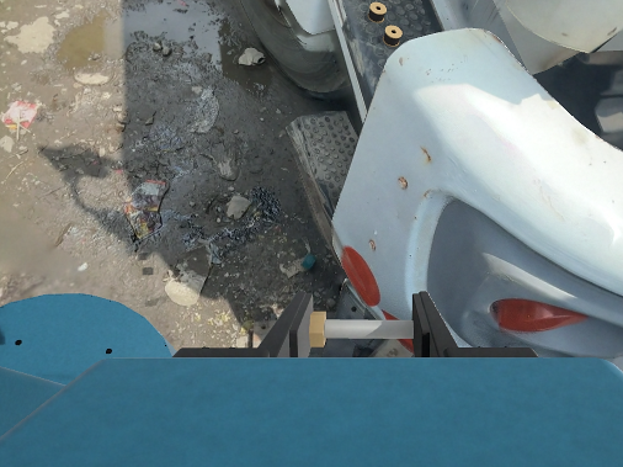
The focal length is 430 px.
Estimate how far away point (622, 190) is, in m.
0.320
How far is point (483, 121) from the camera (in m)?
0.297
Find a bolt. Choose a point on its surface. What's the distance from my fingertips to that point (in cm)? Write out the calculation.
Where the fingertips would meet: pixel (362, 316), depth ≈ 19.9 cm
Bolt: pixel (390, 328), depth ≈ 19.0 cm
Forward = object depth − fingertip depth = 19.0 − 19.9 = -0.9 cm
Right of the fingertips ≈ 1.3 cm
Down from the fingertips ≈ 0.3 cm
Total distance = √(forward² + right² + down²) = √((-0.9)² + 1.3² + 0.3²) = 1.6 cm
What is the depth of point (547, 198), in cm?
30.5
